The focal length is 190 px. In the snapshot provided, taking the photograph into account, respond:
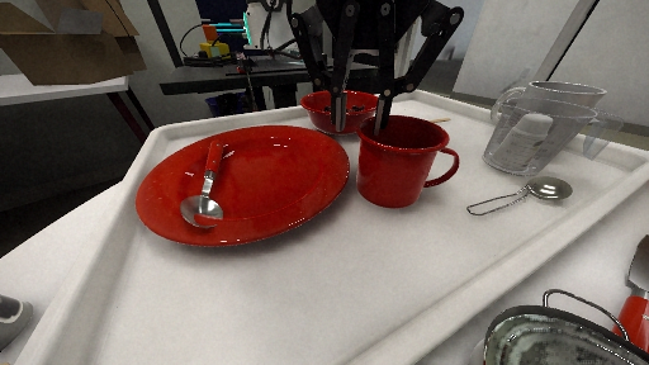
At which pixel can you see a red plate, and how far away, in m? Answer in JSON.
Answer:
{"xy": [259, 178], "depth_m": 0.264}

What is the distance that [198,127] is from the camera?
1.236ft

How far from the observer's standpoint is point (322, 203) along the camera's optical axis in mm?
196

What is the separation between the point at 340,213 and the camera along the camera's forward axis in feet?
0.710

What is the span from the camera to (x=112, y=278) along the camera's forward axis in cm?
15.4

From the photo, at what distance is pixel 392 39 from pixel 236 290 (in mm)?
232

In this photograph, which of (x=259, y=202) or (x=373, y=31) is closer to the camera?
(x=373, y=31)

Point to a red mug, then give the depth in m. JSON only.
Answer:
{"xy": [391, 164], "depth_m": 0.183}

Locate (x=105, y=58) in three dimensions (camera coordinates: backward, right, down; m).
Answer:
(-0.878, -1.001, -0.566)

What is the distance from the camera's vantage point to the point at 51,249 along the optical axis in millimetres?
191

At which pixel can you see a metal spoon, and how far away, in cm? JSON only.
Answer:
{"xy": [189, 205], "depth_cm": 19.8}

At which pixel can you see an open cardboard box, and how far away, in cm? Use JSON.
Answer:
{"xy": [84, 52], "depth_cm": 79.5}

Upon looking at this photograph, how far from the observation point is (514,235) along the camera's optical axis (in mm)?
191

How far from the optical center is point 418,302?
0.145 m

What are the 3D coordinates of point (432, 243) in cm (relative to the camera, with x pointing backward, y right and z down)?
(-18.4, 10.4, 5.9)

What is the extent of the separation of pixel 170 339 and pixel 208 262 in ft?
0.177

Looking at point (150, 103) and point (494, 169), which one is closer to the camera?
point (494, 169)

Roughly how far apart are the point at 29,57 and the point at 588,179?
165.3cm

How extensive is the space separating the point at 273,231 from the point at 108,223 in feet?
0.497

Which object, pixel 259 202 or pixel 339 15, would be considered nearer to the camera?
pixel 339 15

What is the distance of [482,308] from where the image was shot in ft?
0.392

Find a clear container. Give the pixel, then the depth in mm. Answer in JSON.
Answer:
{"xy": [524, 121], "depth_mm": 234}

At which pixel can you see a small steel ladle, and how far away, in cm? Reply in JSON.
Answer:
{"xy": [550, 185], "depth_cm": 23.7}
